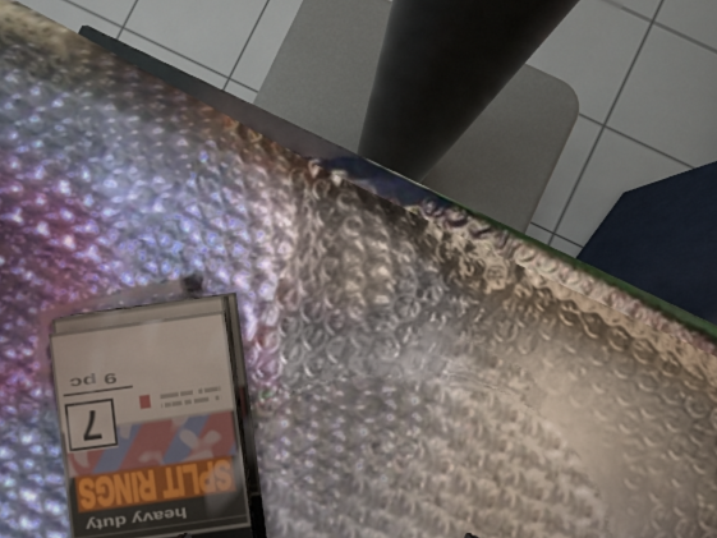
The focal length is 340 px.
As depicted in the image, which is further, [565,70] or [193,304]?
[565,70]

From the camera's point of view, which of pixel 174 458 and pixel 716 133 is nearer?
pixel 174 458

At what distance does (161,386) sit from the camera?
119mm

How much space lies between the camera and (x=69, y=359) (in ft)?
0.38

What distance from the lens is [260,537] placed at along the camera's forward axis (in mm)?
126

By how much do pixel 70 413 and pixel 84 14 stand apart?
1.21m

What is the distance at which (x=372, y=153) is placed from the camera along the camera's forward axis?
0.50 metres

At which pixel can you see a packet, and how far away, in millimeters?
[254,487], 127 millimeters

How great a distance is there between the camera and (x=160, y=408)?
11.8 cm

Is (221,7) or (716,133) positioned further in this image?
(716,133)

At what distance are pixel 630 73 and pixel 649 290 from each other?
2.206 feet

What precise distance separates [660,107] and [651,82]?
7.2 cm

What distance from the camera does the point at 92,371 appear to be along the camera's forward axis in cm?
11.6

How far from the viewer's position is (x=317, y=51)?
2.092 feet

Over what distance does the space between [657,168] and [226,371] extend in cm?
122.6

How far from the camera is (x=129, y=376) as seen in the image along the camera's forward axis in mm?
117

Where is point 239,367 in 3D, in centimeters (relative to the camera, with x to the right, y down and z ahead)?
(-5.0, 4.1, 13.0)

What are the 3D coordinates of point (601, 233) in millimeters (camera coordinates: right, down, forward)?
(594, -83, 922)
